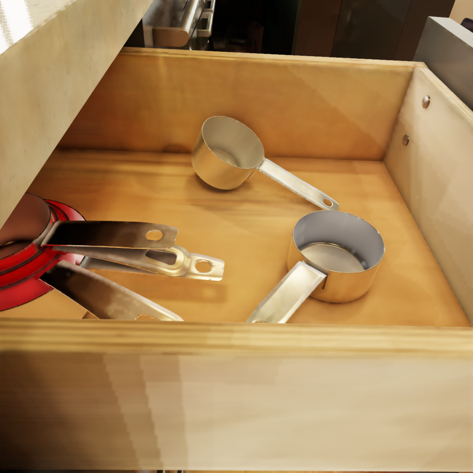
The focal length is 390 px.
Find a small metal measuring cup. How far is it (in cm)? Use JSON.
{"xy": [225, 156], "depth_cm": 33.6}
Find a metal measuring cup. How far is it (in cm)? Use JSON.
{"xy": [350, 264], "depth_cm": 26.1}
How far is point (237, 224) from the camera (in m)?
0.288
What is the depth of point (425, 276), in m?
0.259
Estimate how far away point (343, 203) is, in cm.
31.4
